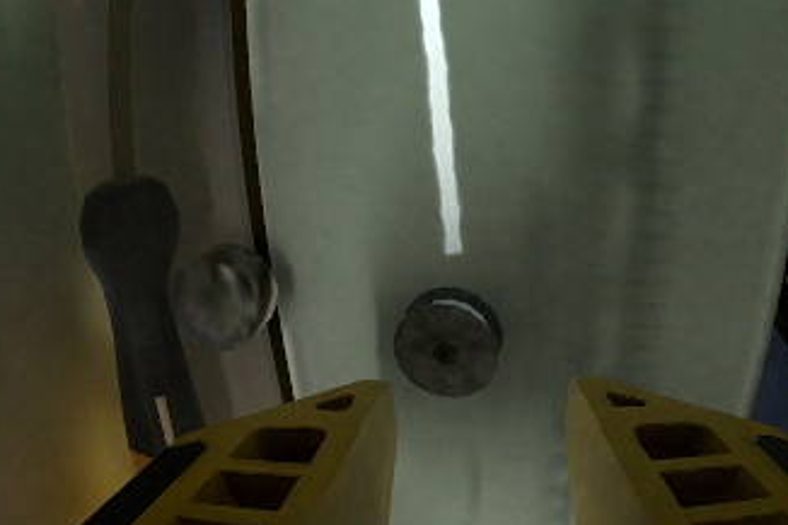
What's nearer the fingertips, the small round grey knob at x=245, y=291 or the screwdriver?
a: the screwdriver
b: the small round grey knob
b
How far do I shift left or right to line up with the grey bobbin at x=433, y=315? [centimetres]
Left by 0.9 cm.
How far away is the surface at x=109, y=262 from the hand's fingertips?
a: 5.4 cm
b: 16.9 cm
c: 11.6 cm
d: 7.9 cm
d
